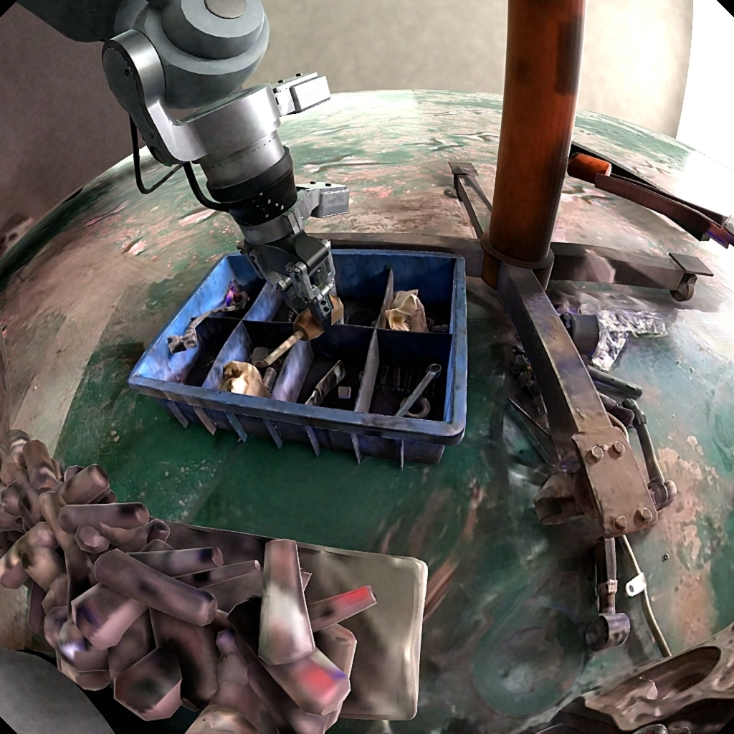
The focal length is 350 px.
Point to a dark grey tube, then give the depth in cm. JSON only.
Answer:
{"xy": [605, 380], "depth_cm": 44.7}

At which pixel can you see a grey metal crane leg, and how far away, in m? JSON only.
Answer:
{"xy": [599, 498], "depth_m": 0.253}

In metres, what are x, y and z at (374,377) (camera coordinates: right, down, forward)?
(0.010, 0.014, 0.479)

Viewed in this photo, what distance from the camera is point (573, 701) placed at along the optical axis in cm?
19.5

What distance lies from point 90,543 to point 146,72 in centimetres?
26.7

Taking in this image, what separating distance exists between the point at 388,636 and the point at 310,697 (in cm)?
10.6

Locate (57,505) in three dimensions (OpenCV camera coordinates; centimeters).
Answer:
(-21.8, 9.8, 16.3)

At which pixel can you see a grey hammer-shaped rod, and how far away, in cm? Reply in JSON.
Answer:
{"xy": [607, 628], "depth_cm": 21.5}

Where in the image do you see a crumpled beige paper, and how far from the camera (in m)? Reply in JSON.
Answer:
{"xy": [408, 314], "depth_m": 0.465}

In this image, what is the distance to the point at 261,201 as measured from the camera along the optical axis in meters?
0.223

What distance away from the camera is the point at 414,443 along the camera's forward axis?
37.2 centimetres

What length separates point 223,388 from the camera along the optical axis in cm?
43.9

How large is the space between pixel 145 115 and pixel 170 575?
0.842 feet

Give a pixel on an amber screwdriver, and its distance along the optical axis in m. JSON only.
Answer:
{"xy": [302, 325], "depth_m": 0.358}

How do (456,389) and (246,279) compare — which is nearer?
(456,389)

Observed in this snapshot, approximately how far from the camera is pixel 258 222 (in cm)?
24.1

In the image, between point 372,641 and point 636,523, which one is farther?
point 636,523

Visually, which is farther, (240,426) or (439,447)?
(240,426)

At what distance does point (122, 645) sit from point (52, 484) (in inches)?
6.45

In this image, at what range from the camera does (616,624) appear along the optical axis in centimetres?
21.7

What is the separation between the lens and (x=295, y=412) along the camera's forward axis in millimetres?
352

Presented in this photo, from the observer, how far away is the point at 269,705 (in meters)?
0.094
